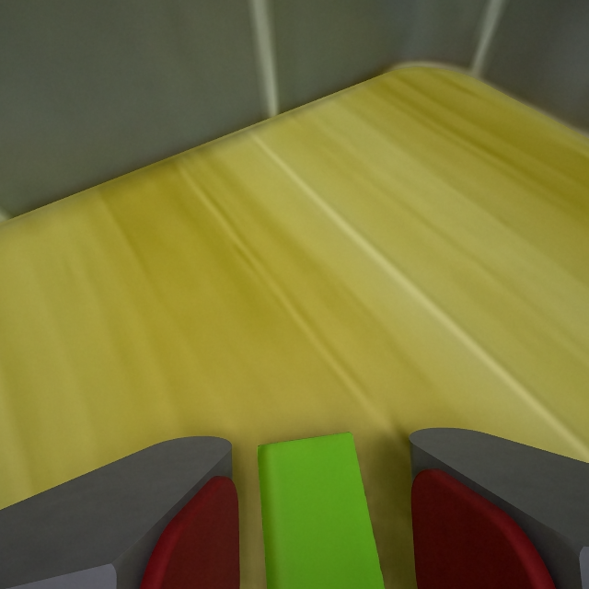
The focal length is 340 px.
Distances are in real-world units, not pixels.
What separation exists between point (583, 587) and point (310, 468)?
0.222ft

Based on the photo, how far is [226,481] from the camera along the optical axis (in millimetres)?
63

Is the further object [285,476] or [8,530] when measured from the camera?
[285,476]

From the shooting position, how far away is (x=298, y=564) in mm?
86

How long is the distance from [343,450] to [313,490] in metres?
0.013

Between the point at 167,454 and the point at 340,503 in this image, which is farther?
the point at 340,503

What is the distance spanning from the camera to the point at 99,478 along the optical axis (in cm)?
6.0

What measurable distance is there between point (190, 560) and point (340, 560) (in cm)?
5.4

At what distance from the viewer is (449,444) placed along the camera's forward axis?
7.1 cm

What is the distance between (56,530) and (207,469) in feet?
0.076

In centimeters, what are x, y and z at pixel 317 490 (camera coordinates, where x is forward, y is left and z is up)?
(9.4, -0.6, -5.4)

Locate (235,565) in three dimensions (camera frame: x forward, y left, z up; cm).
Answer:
(6.5, 1.1, -5.1)

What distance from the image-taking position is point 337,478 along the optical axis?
96mm

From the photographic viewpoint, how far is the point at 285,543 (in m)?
0.088

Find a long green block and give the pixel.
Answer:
(297,551)

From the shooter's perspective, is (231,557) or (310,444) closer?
(231,557)

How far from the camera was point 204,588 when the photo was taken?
5.2cm

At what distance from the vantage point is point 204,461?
66 millimetres
